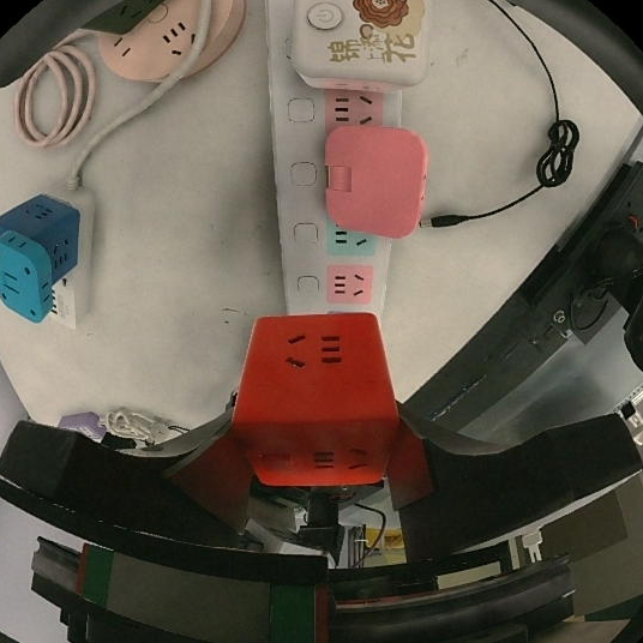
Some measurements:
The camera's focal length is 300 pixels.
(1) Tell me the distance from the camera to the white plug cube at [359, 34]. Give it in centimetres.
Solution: 8.3 centimeters
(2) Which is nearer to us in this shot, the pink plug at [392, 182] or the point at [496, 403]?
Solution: the pink plug at [392, 182]
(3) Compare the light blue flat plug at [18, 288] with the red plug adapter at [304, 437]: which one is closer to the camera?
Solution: the red plug adapter
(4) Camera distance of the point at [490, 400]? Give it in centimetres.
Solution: 35.9 centimeters
